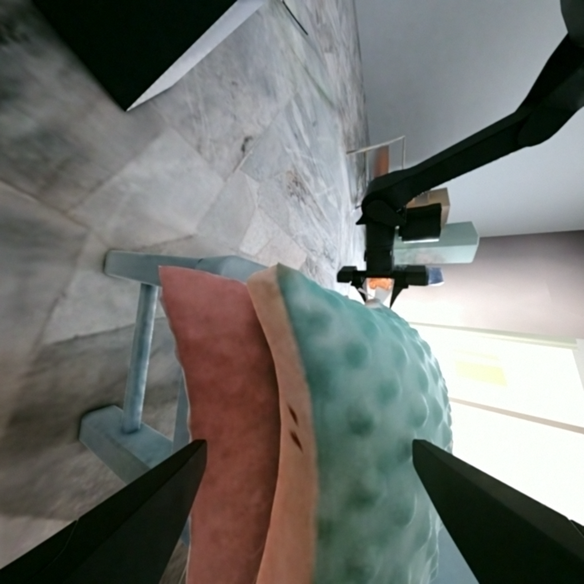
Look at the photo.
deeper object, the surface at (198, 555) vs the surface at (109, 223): The surface at (109, 223)
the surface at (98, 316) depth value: 13 inches
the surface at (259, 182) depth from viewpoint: 26 inches
